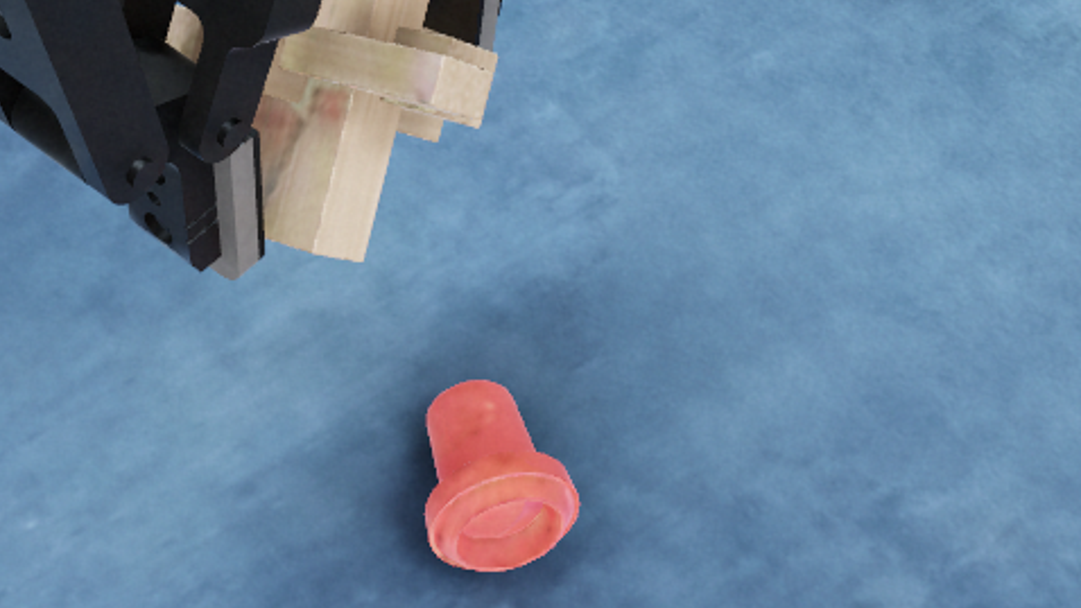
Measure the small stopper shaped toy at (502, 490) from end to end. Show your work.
Actual size: about 3.8 cm
Edges: (502, 387), (502, 569)
Apparent size = 569 - 387 = 182 px
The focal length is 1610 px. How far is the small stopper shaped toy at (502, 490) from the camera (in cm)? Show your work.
Distance from the camera = focal length * actual size / apparent size = 1610 * 3.8 / 182 = 33.6 cm
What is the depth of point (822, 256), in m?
0.40
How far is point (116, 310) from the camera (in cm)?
35.4
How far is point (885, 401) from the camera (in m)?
0.38
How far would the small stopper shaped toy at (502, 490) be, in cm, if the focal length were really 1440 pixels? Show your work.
Distance from the camera = focal length * actual size / apparent size = 1440 * 3.8 / 182 = 30.1 cm
